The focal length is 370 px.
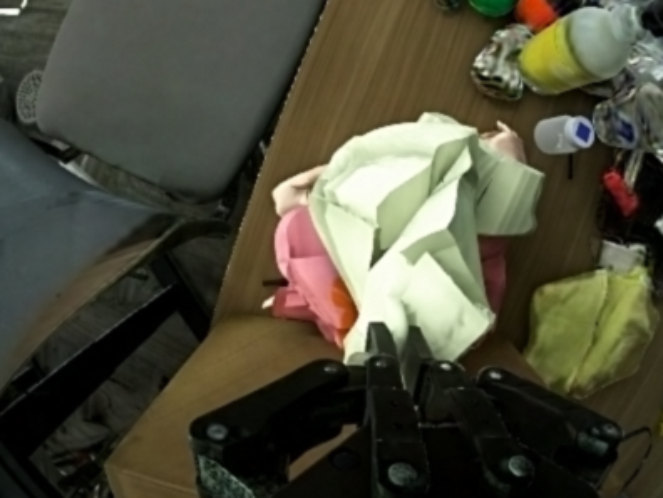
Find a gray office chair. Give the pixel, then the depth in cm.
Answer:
[220, 51], 48.6 cm

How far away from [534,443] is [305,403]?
7.7cm

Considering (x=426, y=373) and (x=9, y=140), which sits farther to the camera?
(x=9, y=140)

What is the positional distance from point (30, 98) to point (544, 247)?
170.5 cm

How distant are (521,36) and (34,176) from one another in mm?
628

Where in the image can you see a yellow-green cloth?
(563, 322)

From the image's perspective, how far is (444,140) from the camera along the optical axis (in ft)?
0.563

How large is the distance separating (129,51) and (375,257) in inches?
22.84

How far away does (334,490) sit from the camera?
0.222 ft

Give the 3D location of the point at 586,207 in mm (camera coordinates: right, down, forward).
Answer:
(307, -50, 366)

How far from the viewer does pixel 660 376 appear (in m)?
0.411

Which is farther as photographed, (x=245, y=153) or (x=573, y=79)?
(x=245, y=153)

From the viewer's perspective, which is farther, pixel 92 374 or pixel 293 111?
pixel 92 374

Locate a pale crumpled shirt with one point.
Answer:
(390, 233)

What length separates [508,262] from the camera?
15.12 inches

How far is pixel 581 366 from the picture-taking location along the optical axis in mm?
372

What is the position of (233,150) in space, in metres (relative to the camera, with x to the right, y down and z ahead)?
(-0.142, -0.145, 0.511)

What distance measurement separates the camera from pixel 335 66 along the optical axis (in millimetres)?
349

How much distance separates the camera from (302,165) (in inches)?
14.64

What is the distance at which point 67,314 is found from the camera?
8.91 inches
